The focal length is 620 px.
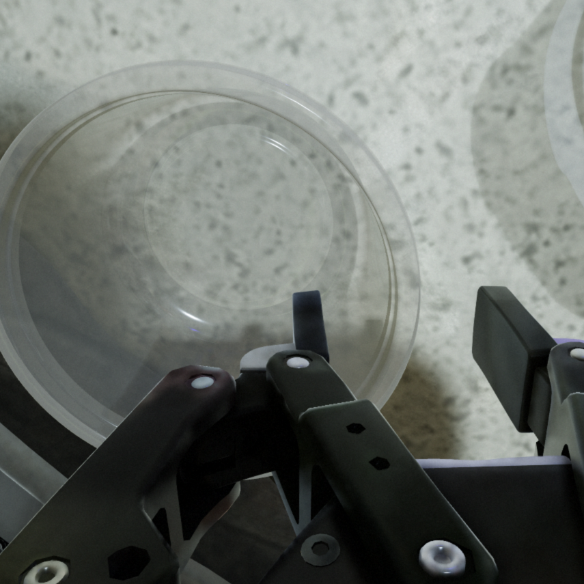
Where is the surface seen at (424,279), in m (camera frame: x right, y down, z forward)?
(0.056, -0.005, 0.264)

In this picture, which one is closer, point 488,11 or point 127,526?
point 127,526

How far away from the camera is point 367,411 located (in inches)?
4.00

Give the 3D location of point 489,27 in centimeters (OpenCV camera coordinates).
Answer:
(7.0, -9.4, 22.0)

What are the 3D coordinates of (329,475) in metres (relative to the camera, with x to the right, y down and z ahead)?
(0.006, 0.027, 0.092)

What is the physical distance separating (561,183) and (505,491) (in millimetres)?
181

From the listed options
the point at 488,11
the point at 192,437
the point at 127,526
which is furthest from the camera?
the point at 488,11

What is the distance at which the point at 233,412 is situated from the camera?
11.8cm

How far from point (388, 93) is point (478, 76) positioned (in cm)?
3.3

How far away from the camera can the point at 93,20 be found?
0.231 metres

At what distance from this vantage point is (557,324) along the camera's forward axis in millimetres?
267

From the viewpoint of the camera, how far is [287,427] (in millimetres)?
123

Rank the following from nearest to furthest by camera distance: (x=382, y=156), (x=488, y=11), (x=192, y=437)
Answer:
(x=192, y=437)
(x=488, y=11)
(x=382, y=156)

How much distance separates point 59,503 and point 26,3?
208mm

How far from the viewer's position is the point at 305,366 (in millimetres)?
123

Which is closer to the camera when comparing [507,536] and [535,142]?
[507,536]

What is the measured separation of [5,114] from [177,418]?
0.196 meters

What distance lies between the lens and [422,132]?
9.37 inches

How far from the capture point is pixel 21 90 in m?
0.245

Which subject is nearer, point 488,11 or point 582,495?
point 582,495

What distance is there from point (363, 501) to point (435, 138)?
185mm

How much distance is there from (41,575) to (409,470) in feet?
0.162

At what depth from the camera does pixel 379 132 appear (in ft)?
0.785
